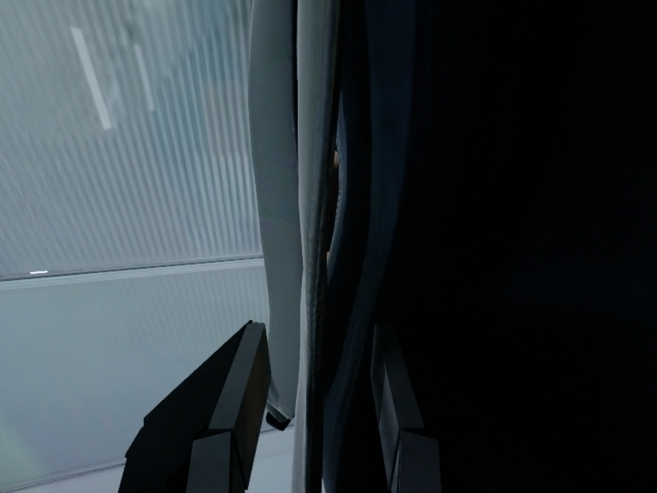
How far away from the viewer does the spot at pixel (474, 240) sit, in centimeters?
It's roughly 9.6 centimeters from the lens.

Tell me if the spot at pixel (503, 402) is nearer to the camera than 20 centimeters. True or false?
True.

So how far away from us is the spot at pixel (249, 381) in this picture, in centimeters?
Close to 8.0 centimeters.

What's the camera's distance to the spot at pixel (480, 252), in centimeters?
Looks like 9.5 centimeters.

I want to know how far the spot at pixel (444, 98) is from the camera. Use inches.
Its depth is about 3.6 inches.

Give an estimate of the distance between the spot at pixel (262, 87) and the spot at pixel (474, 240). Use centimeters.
roughly 14.1 centimeters

